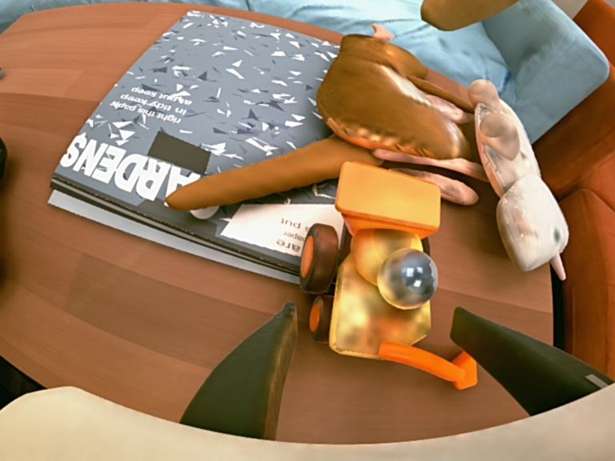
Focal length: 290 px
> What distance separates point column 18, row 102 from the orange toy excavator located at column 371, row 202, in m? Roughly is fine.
Somewhere around 0.38 m.
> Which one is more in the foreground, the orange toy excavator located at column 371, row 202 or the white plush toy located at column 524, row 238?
Pretty sure it's the orange toy excavator.
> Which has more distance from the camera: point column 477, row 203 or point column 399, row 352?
That would be point column 477, row 203.
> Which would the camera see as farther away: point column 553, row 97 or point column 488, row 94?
Point column 553, row 97, it's more distant.
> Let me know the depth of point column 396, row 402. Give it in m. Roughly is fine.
0.17 m or so.
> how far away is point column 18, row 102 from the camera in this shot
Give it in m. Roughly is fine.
Close to 0.18 m.
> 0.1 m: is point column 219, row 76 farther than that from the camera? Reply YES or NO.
YES
